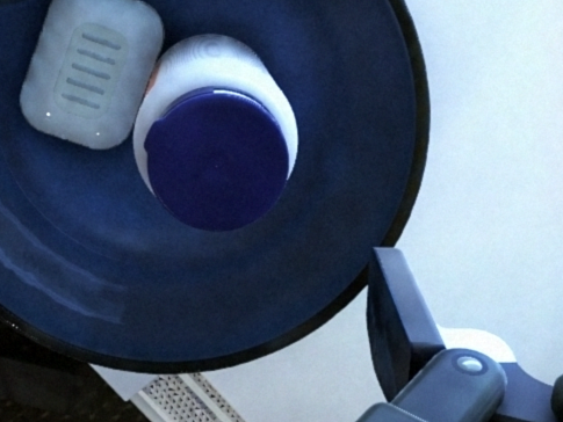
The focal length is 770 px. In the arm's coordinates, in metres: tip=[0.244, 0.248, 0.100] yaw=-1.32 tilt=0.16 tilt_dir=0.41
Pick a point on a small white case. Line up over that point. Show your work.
Small white case: at (76, 84)
Going straight down, the gripper lands at: (180, 221)
Offset right in the picture ≈ -0.043 m
Offset up in the picture ≈ 0.025 m
Picture right, in the arm's axes = (cos(yaw), sin(yaw)) = (cos(-1.32), sin(-1.32)) = (0.248, -0.969)
Picture up, in the arm's axes = (-sin(yaw), cos(yaw)) = (0.969, 0.248)
Move = offset right * picture right + offset up * picture up = -0.043 * (0.248, -0.969) + 0.025 * (0.969, 0.248) = (0.014, 0.048) m
Goal = tip + move = (0.244, 0.248) + (0.014, 0.048) = (0.258, 0.296) m
Length of the move = sqrt(0.014^2 + 0.048^2) = 0.050 m
Lined up to begin with (within 0.02 m)? 0.050 >= 0.02, so no
